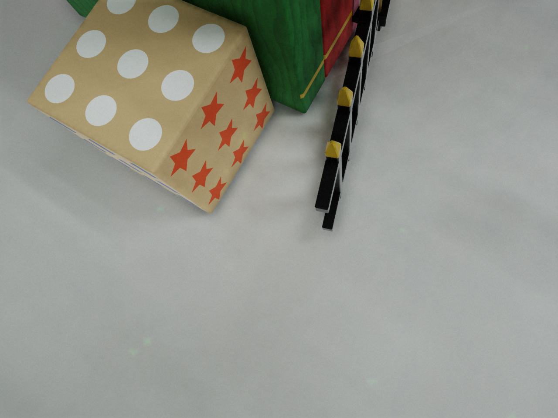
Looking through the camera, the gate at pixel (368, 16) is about 12.3 cm away.
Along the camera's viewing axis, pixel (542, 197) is 15.2 cm out.
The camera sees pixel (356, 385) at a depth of 14.6 cm.
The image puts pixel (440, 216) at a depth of 15.6 cm.
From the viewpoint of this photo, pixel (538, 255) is 14.7 cm away.
